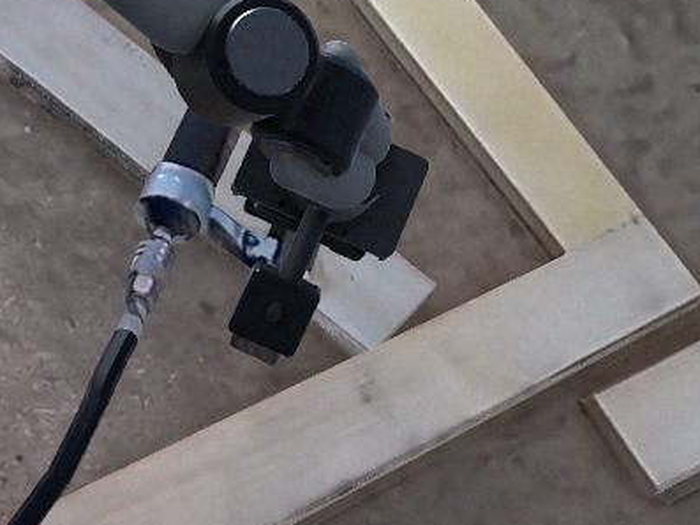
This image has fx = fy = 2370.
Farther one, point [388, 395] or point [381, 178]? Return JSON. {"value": "point [388, 395]"}
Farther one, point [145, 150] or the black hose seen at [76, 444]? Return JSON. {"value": "point [145, 150]"}
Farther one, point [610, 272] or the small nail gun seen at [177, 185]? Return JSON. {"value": "point [610, 272]"}
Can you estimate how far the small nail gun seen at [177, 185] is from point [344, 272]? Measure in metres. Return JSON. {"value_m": 0.21}
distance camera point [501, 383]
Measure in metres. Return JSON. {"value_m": 1.59}
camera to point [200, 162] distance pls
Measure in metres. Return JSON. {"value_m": 1.43}
